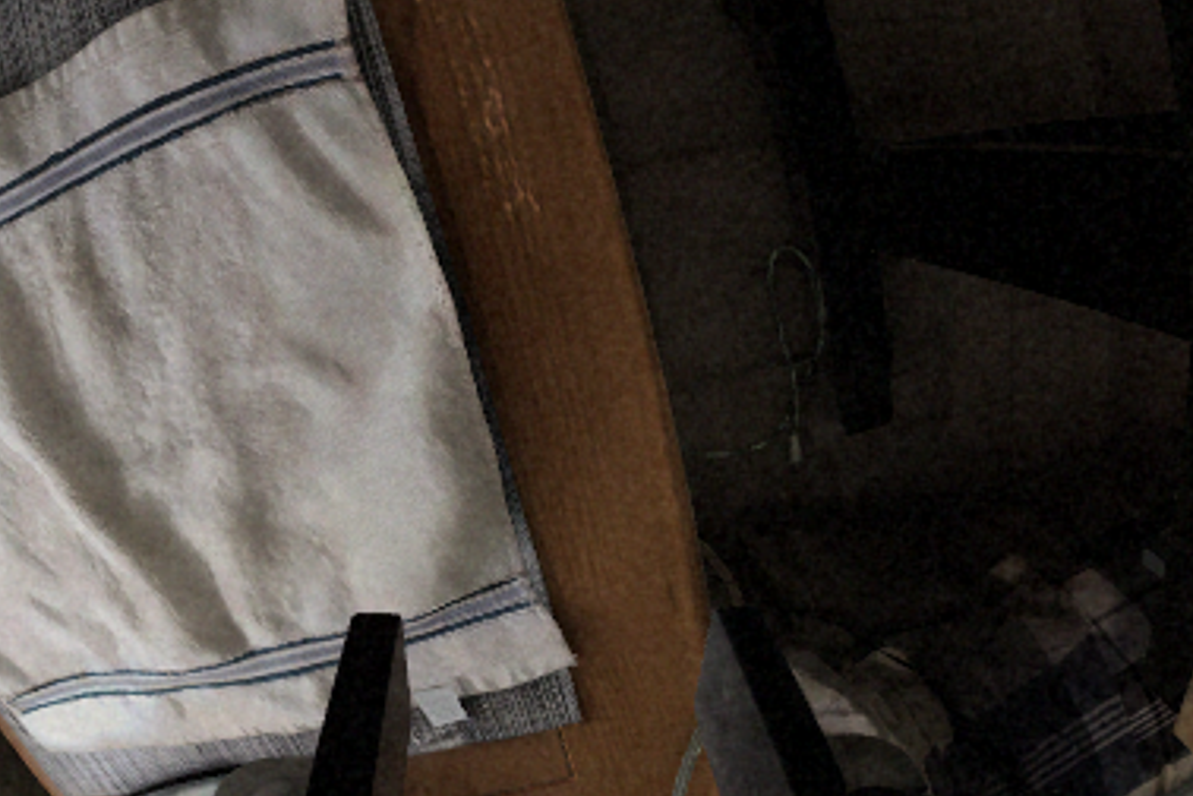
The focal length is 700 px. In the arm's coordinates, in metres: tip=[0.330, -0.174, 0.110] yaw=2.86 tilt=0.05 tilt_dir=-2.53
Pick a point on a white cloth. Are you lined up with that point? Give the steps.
White cloth: pixel (301, 443)
Where the gripper would land: (510, 368)
Offset right in the image ≈ -0.082 m
Offset up in the image ≈ -0.028 m
Image right, in the arm's axes = (cos(yaw), sin(yaw)) = (cos(2.86), sin(2.86)) = (-0.961, 0.278)
Image up, in the arm's axes = (-sin(yaw), cos(yaw)) = (-0.278, -0.961)
Move = offset right × image right + offset up × image up = -0.082 × (-0.961, 0.278) + (-0.028) × (-0.278, -0.961) = (0.087, 0.004) m
New position = tip + move = (0.330, -0.174) + (0.087, 0.004) = (0.417, -0.170) m
Length of the move = √(0.087² + 0.004²) = 0.087 m
Lined up (within 0.02 m)? 0.087 ≥ 0.02, so no
